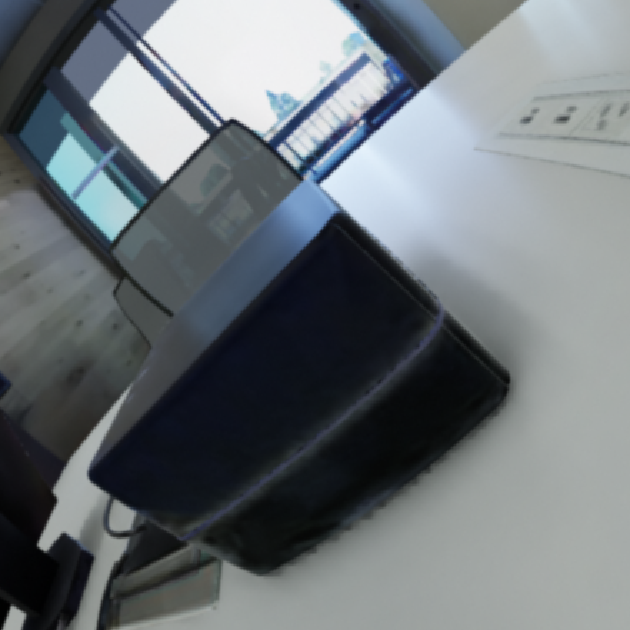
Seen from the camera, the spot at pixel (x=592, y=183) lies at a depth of 4.6 inches.
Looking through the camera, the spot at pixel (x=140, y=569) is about 7.3 inches away.
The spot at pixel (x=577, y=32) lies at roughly 8.3 inches from the camera.
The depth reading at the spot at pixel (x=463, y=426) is 3.9 inches.
